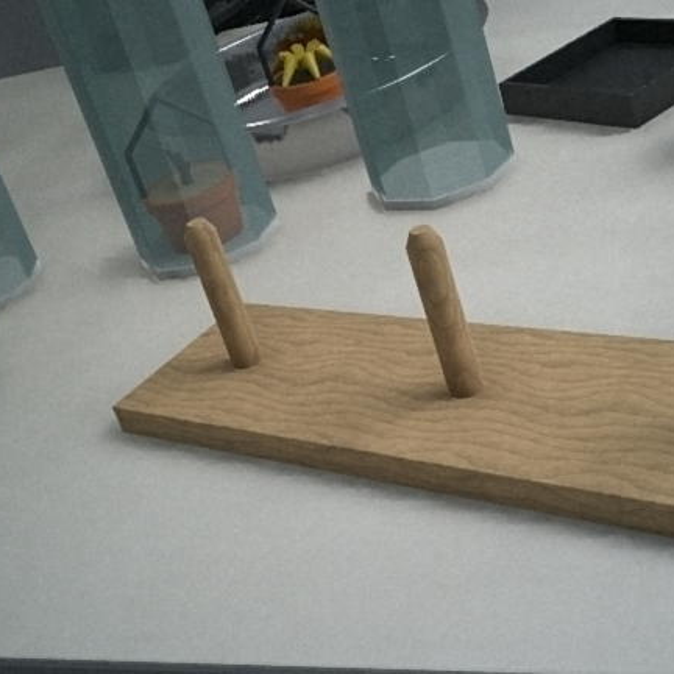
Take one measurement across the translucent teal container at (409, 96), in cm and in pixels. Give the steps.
Real size: about 8.0 cm
Edge pixels: (348, 112), (494, 75)
Size in pixels = sqrt((494 - 348)^2 + (112 - 75)^2) = 151 px
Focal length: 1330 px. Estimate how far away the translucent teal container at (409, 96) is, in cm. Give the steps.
Distance = focal length * real size / size in pixels = 1330 * 8.0 / 151 = 70.5 cm
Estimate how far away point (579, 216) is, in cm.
65.3
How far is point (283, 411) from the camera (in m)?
0.54
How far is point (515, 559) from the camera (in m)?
0.44
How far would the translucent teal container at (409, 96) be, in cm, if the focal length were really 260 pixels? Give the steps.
Distance = focal length * real size / size in pixels = 260 * 8.0 / 151 = 13.8 cm
